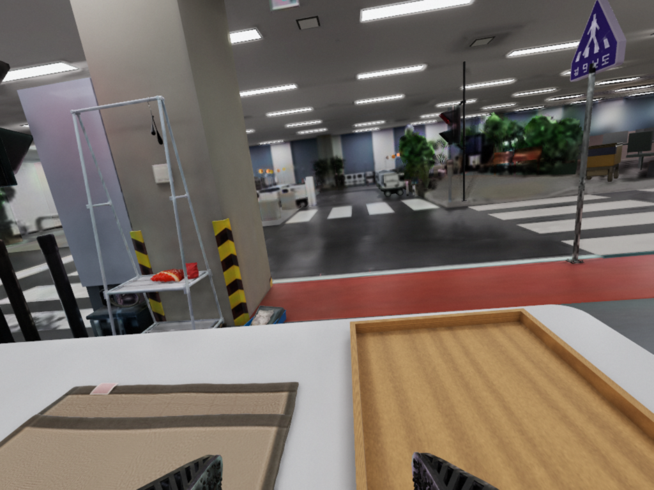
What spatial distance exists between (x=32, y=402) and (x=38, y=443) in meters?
0.11

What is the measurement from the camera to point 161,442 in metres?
0.32

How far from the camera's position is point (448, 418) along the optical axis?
30.4cm

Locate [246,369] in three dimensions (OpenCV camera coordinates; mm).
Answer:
(-113, 176, 430)

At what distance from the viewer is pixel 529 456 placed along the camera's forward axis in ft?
0.85

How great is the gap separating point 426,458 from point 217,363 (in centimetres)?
42.7

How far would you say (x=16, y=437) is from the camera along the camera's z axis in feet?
1.15

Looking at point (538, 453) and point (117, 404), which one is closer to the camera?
point (538, 453)

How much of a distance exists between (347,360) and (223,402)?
16.5 cm

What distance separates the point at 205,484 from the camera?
0.08 m

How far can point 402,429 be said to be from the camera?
0.975ft

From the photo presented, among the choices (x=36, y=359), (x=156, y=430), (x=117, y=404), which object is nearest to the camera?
(x=156, y=430)

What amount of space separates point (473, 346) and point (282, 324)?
1.009 feet

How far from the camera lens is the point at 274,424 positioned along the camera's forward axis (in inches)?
12.82

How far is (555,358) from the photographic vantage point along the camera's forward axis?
369mm

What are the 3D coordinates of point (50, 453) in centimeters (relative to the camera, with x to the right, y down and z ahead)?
(-29.2, 22.0, 32.2)

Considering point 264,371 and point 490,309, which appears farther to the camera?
point 490,309
